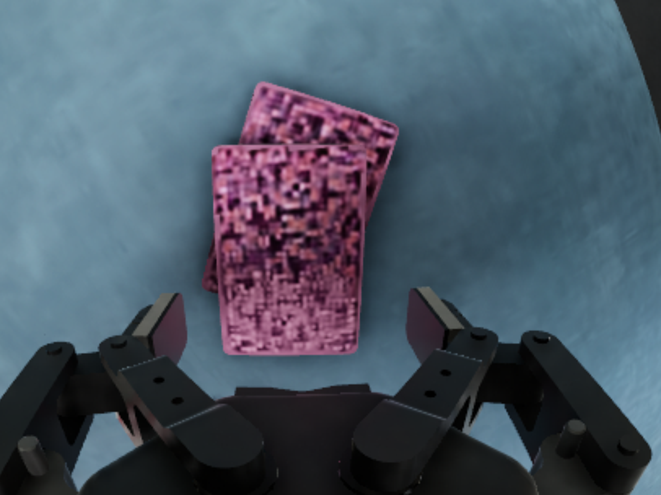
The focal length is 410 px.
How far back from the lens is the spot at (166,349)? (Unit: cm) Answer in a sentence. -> In this image, the depth of the spot at (166,349) is roughly 12.0 cm.
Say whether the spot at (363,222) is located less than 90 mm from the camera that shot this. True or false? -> False
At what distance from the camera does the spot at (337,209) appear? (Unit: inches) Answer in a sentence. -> In this image, the depth of the spot at (337,209) is roughly 6.2 in.
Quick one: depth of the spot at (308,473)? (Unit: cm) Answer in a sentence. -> The camera is separated from the spot at (308,473) by 6.3 cm.
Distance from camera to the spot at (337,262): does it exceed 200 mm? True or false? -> False
